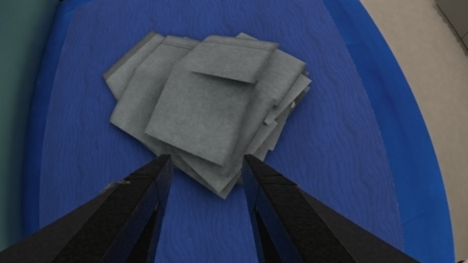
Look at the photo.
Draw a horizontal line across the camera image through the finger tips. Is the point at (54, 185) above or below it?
In the camera image, the point at (54, 185) is below the finger tips.
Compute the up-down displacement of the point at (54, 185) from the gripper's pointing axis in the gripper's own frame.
Looks like 15.4 cm down.
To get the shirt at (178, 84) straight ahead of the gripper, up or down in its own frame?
Move down.
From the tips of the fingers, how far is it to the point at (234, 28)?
My estimate: 24.9 cm.
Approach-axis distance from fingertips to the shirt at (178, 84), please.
13.0 cm in the pointing direction.
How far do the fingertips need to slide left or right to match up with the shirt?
Just about 3.0 cm left.
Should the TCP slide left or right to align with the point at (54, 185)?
For the point at (54, 185), it's left.
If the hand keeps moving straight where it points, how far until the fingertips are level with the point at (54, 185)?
Approximately 9.0 cm.
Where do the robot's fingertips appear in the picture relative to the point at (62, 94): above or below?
In the picture, the robot's fingertips are below the point at (62, 94).
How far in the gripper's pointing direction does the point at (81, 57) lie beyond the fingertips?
Around 25.4 cm to go.
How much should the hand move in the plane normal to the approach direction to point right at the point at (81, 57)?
Shift 20.5 cm left and 4.2 cm down.
